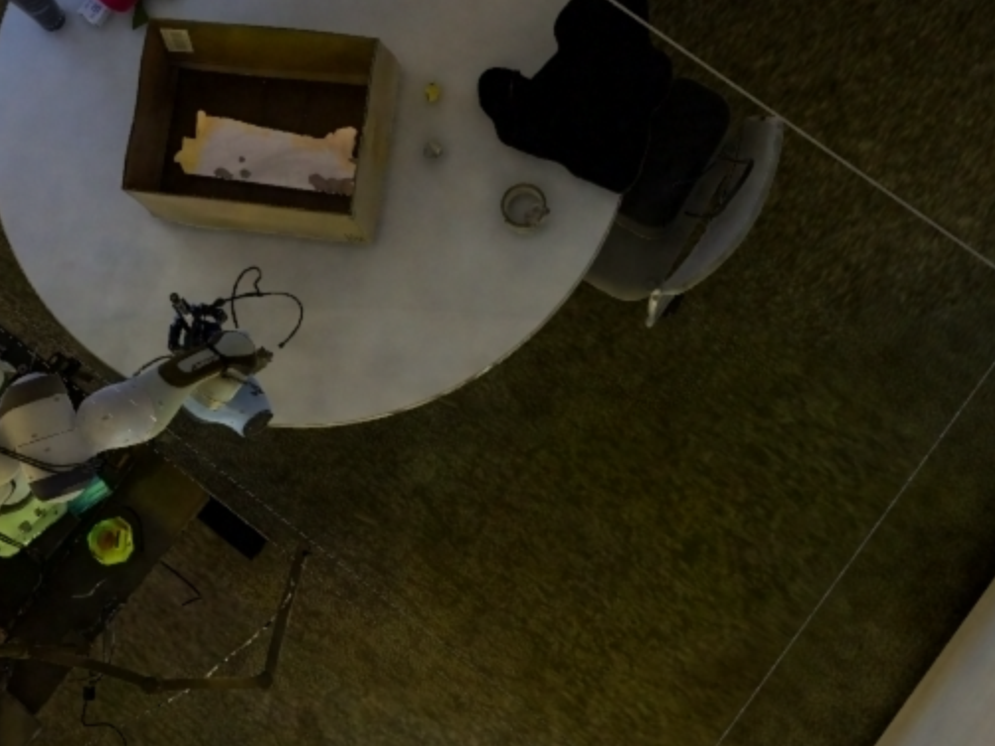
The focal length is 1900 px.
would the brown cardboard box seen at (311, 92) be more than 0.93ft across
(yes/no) Yes.
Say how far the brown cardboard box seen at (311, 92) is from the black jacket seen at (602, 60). My estimate is 2.0ft.
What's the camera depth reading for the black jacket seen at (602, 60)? Looks like 12.5ft.
